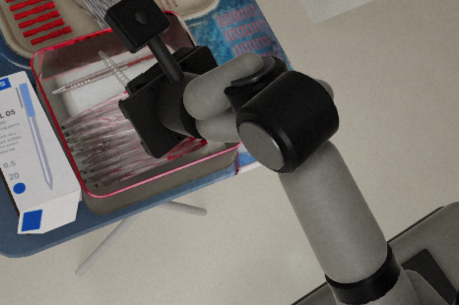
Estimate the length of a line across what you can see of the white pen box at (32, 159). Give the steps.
Real size ≈ 16.4 cm
Edge pixels: (4, 76), (55, 228)
Size in pixels = sqrt((55 - 4)^2 + (228 - 76)^2) = 160 px
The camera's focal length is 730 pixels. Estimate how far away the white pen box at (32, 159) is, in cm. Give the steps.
Depth = focal length * real size / size in pixels = 730 * 16.4 / 160 = 74.8 cm
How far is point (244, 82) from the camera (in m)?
0.591
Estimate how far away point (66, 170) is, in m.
0.703
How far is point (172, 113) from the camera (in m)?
0.640
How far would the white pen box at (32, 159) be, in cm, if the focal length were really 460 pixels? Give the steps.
Depth = focal length * real size / size in pixels = 460 * 16.4 / 160 = 47.1 cm
